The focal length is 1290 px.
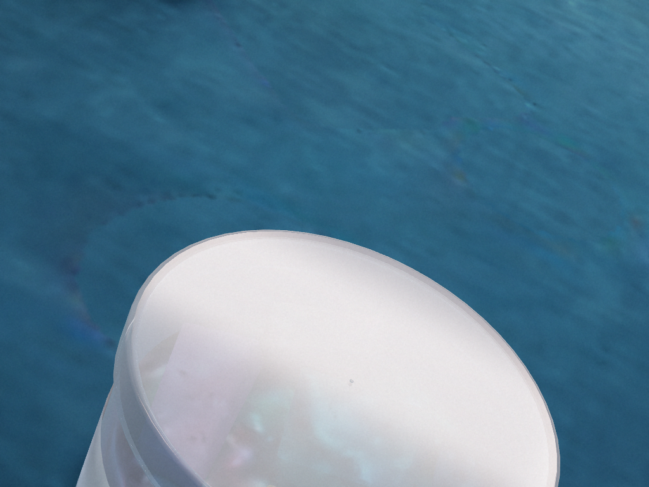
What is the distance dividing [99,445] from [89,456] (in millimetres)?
11

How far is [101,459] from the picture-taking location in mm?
282

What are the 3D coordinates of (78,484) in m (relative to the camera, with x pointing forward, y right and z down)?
(0.303, -0.058, 0.057)

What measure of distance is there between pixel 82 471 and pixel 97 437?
0.062 ft

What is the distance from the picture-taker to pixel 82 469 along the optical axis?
30.3 centimetres

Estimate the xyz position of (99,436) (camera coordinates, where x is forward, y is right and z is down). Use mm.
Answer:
(288, -50, 43)

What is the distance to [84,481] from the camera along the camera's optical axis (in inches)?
11.61

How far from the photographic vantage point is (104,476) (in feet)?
0.915

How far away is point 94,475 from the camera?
286 mm

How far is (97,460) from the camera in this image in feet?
0.934

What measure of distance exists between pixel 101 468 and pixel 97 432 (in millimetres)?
13

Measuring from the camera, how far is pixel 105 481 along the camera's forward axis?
0.278 meters

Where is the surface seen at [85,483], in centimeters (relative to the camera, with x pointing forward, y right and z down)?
(29.4, -5.5, 5.5)

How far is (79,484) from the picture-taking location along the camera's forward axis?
302mm

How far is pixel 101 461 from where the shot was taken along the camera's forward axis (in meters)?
0.282
